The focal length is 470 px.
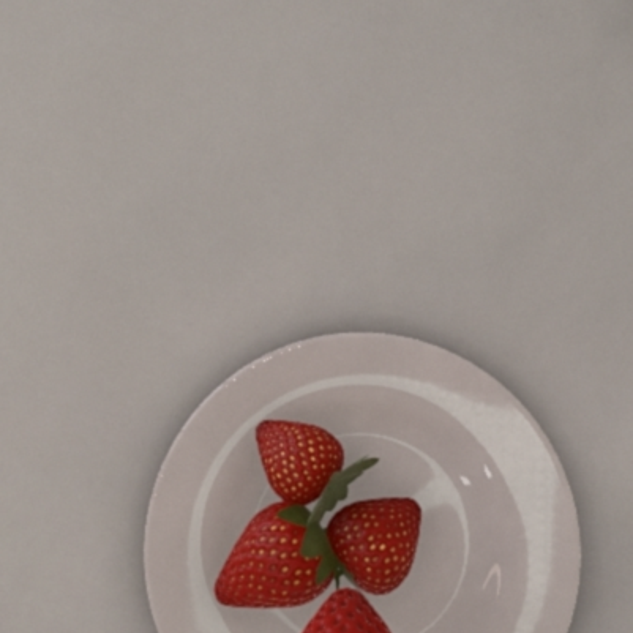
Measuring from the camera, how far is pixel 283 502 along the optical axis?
156 mm

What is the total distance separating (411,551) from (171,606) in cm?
8.8

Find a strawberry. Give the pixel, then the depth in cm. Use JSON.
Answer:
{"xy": [360, 539], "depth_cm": 14.2}

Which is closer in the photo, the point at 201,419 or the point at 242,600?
the point at 242,600

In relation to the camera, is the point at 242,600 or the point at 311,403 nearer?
the point at 242,600

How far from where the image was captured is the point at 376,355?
0.173 metres

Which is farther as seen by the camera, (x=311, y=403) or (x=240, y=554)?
(x=311, y=403)

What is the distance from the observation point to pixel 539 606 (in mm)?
152

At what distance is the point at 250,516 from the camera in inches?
6.65

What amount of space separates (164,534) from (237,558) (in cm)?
3.3

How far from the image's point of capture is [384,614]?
160mm

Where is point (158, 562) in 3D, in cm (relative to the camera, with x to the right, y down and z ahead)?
(-5.7, 8.9, 15.8)

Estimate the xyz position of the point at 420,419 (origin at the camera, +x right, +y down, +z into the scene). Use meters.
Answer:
(0.039, 0.039, 0.172)

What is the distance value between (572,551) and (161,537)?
0.148 m

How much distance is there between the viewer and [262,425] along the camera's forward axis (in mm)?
166

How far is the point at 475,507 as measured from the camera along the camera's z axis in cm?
16.7

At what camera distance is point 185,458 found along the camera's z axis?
0.166 m

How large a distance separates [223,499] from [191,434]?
0.027m
